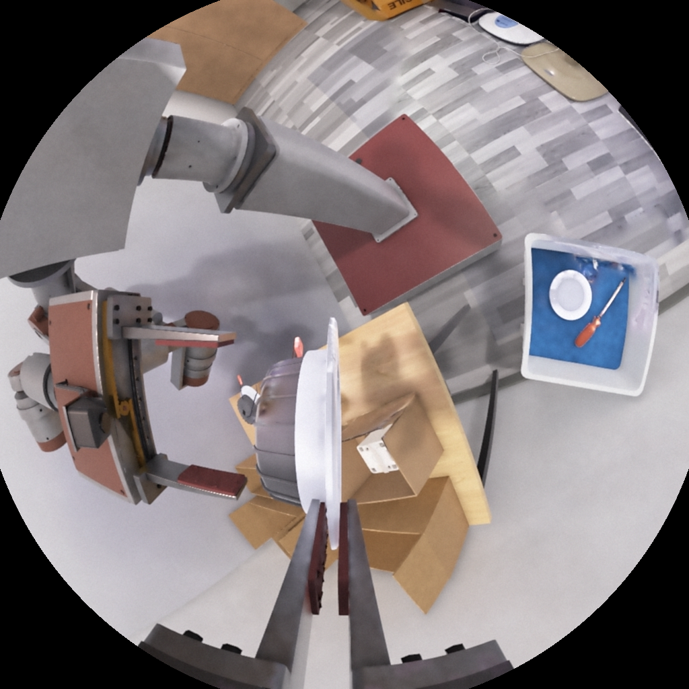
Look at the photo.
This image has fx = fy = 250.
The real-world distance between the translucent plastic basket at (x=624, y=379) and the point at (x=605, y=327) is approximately 152 millimetres.
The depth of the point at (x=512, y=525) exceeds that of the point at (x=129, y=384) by 181 millimetres.
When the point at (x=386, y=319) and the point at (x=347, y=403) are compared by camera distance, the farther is the point at (x=347, y=403).
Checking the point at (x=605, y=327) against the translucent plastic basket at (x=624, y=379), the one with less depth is the translucent plastic basket at (x=624, y=379).
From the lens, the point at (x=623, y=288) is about 355 millimetres away.
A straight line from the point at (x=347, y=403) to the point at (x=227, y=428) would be 468 millimetres long.
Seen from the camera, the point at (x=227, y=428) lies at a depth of 694 millimetres.
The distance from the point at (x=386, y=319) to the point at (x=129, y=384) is 323 millimetres.
